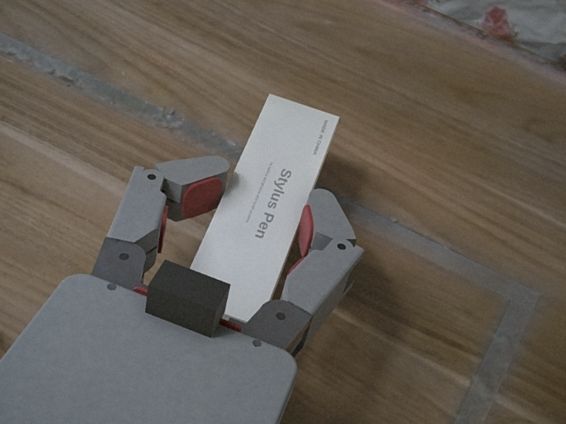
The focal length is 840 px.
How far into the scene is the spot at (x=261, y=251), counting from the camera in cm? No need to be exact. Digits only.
57
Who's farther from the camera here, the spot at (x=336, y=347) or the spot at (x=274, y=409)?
spot at (x=336, y=347)
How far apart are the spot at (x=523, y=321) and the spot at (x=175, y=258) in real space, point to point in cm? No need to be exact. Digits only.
27
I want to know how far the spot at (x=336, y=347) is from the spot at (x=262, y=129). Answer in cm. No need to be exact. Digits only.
17
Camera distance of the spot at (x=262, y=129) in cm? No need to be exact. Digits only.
63
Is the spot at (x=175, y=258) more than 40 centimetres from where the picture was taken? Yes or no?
yes
